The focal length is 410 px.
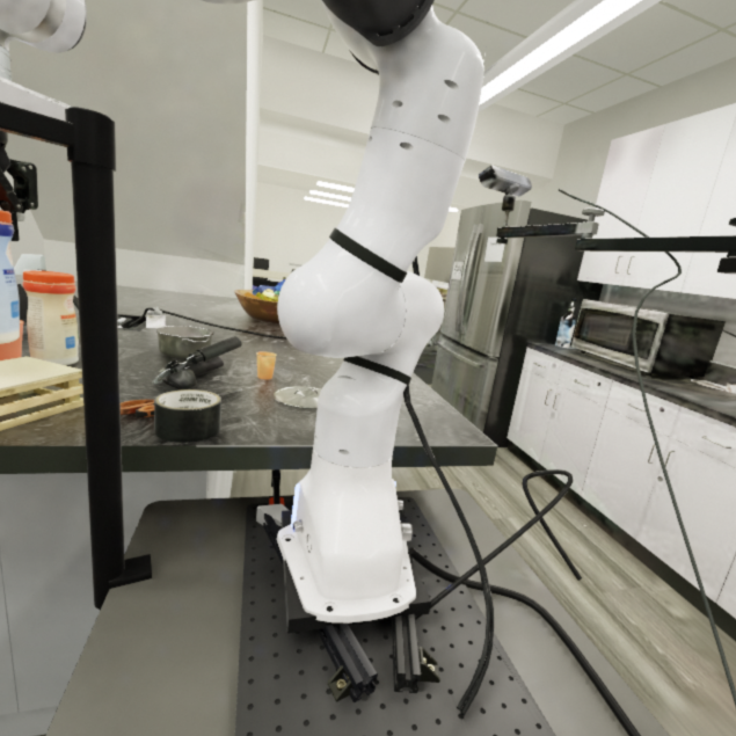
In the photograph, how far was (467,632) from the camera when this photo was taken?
1.665ft

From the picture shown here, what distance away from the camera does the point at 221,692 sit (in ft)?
1.405

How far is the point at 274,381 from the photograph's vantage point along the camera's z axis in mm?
904

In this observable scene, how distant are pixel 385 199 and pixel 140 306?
1397 mm

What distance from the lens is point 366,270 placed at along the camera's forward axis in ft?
1.431

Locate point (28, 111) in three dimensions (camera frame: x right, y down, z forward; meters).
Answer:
(-0.291, -0.221, 0.385)

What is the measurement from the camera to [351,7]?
361 millimetres

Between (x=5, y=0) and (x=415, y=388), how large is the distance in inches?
32.56

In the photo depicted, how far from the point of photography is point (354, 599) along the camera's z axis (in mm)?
481

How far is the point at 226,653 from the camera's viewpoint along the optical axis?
0.470 m

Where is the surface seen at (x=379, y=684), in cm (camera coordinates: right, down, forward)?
(1.4, 33.7, 43.5)

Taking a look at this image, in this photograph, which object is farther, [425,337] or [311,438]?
[311,438]

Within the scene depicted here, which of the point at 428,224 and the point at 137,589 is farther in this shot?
the point at 137,589

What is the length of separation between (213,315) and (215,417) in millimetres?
1042

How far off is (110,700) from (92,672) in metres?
0.042

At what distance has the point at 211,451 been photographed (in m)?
0.594
